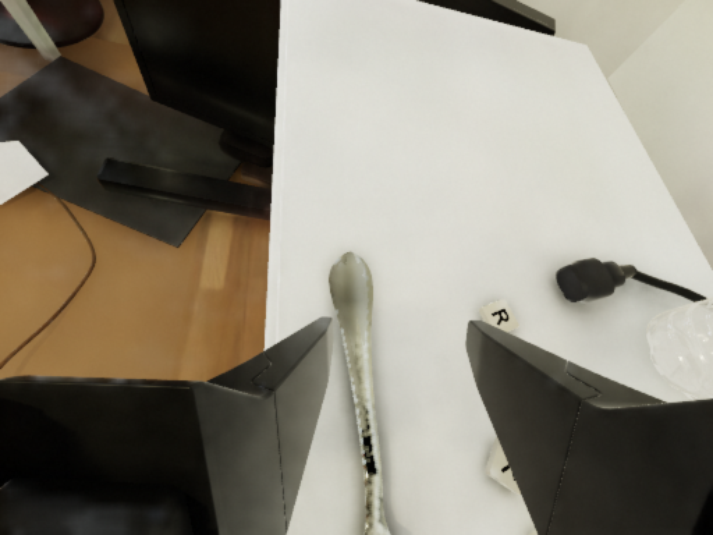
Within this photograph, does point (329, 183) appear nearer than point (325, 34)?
Yes

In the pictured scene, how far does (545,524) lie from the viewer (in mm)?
68

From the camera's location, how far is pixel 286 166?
212 millimetres

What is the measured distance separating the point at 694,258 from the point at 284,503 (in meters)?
0.370

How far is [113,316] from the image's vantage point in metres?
0.701

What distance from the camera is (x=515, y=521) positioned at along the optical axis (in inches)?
6.19

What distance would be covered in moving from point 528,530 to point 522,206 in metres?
0.202

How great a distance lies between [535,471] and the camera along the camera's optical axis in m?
0.070

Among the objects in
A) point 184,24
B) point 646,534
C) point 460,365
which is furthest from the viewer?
point 184,24

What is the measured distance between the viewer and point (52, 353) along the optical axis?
649 mm

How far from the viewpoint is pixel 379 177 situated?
227mm

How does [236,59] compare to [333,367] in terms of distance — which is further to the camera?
[236,59]

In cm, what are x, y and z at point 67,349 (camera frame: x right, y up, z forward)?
(-58.5, -16.5, 65.8)

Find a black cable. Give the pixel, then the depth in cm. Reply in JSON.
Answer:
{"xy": [580, 286], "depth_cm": 20.7}

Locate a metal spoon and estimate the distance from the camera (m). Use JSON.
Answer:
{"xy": [347, 297], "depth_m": 0.180}

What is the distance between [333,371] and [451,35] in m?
0.349

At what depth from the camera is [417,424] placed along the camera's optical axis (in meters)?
0.165

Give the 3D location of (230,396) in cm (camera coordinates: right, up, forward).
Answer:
(-1.7, -1.8, 4.5)

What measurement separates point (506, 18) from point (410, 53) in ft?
1.104
